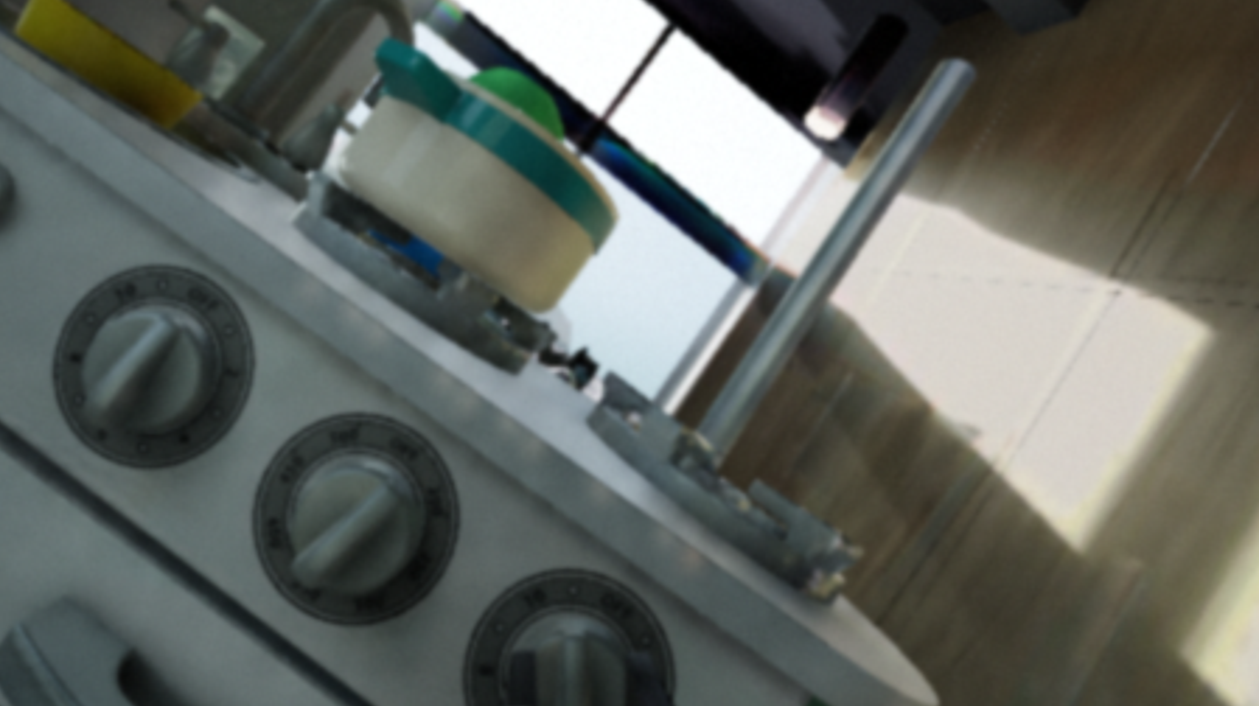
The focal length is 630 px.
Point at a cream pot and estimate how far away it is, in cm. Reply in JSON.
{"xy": [472, 200], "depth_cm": 23.6}
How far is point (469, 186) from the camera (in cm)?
23.5
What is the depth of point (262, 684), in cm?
17.6
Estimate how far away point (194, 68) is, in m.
0.418
